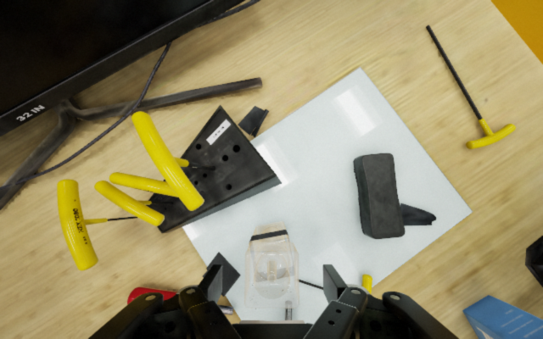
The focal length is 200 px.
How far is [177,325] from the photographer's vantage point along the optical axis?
4.00 inches

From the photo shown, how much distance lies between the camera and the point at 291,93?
34.2cm

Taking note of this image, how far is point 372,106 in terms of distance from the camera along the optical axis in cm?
33.4

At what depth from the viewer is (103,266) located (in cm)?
31.7

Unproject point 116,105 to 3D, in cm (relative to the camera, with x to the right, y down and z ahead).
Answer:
(-25.1, -10.4, 32.1)

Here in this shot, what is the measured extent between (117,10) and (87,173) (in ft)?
0.83

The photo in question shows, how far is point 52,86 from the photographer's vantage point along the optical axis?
0.816 ft

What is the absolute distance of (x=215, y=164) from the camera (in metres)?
0.29

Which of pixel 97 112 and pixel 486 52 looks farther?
pixel 486 52

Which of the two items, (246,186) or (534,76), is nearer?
(246,186)

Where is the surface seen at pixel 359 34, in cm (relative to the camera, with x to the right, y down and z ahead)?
(15.6, -24.0, 35.1)

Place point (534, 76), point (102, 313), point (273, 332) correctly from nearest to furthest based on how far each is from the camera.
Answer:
point (273, 332), point (102, 313), point (534, 76)

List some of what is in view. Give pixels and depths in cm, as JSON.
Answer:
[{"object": "clear plastic container", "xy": [271, 247], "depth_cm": 18.1}, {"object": "yellow hex key", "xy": [141, 121], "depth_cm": 17.4}, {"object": "black eraser", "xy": [376, 202], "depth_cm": 29.2}]

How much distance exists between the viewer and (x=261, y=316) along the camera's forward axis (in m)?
0.30

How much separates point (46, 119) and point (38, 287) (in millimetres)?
276

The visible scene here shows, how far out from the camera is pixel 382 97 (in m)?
0.34

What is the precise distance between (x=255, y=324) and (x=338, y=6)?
1.537 feet

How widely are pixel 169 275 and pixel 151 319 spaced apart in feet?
0.85
